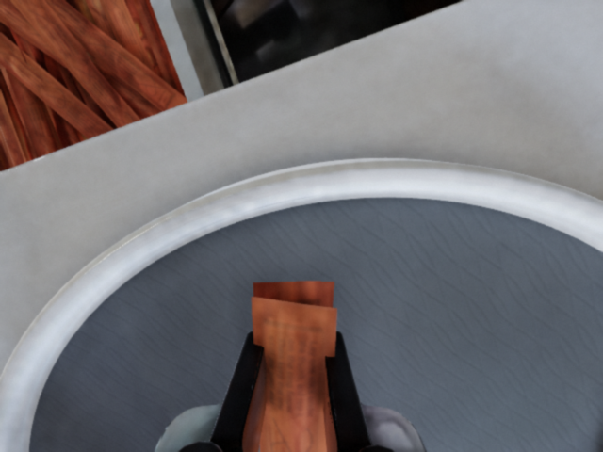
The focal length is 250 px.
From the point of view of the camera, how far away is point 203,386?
13.6cm

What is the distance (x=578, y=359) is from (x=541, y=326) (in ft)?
0.10

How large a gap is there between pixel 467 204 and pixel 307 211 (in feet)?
0.24

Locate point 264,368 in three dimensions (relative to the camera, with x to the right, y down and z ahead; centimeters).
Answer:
(-1.1, 4.3, 7.5)

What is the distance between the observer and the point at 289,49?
0.88 meters

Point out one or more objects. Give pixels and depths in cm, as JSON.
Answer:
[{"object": "chopstick pack", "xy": [45, 23], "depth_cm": 22.6}]

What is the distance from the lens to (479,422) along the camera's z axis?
139 mm

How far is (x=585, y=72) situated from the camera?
121 mm

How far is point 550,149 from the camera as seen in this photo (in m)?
0.13

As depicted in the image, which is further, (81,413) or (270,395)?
(81,413)

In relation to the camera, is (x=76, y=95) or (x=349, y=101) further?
(x=76, y=95)

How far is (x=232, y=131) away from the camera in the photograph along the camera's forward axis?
0.13m

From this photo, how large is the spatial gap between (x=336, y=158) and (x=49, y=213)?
16.3 centimetres

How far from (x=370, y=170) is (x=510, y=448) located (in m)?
0.18

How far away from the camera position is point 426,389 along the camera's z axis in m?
0.13

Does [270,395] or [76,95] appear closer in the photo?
[270,395]

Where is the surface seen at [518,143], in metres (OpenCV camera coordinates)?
(0.112, -0.042, 0.129)

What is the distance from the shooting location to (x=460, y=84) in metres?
0.12
